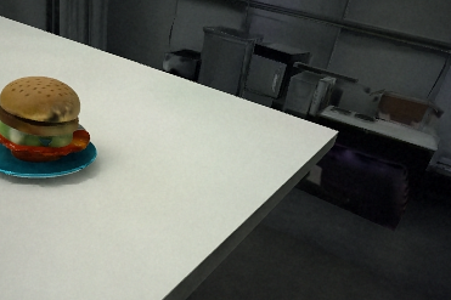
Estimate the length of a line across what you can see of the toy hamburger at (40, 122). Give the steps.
Real span ≈ 7.5 cm
Opposite edges: (40, 76), (40, 162)
Apparent span = 162 - 76 = 86 px
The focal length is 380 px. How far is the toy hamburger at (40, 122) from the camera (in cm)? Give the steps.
Depth = focal length * real span / apparent span = 380 * 7.5 / 86 = 33.1 cm
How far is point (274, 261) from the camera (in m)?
1.568
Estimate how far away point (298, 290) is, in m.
1.440
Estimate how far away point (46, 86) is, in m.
0.329
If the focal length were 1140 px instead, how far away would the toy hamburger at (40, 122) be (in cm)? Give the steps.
Depth = focal length * real span / apparent span = 1140 * 7.5 / 86 = 99.4 cm
